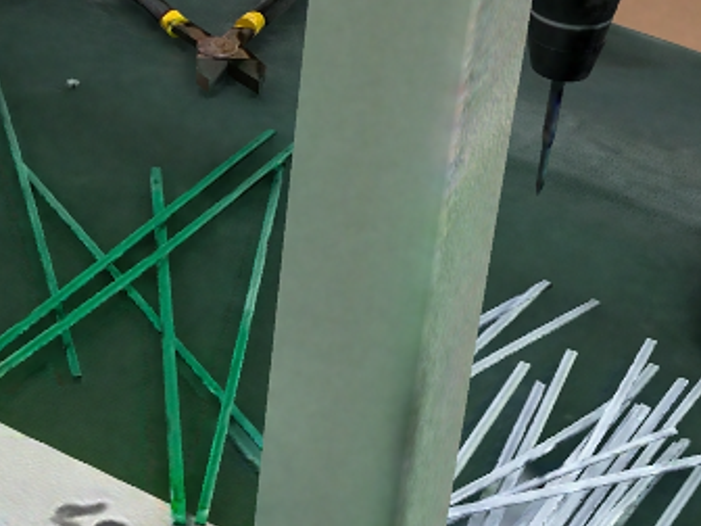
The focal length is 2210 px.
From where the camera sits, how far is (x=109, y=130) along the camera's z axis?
2.826 ft

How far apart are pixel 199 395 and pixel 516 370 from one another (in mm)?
109

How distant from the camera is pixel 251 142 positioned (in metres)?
0.855

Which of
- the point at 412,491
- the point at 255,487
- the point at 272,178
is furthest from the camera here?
the point at 272,178

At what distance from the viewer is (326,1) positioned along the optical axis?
1.662 ft

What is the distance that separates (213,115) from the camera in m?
0.879

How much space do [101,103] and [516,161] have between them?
16.6 cm

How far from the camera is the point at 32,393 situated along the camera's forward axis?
71.6 cm

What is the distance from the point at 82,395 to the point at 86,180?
0.134 m

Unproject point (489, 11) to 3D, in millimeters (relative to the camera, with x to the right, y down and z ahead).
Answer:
(31, -56, 499)

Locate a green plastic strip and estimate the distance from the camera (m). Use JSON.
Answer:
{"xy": [103, 295], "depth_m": 0.752}

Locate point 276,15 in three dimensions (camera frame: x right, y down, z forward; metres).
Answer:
(-0.032, -0.106, 0.946)

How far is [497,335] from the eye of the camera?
0.772 metres

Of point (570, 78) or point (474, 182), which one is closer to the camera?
point (474, 182)

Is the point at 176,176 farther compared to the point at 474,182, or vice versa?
the point at 176,176

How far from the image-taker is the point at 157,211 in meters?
0.809

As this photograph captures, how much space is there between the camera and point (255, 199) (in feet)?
2.722

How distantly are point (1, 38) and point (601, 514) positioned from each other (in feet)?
1.179
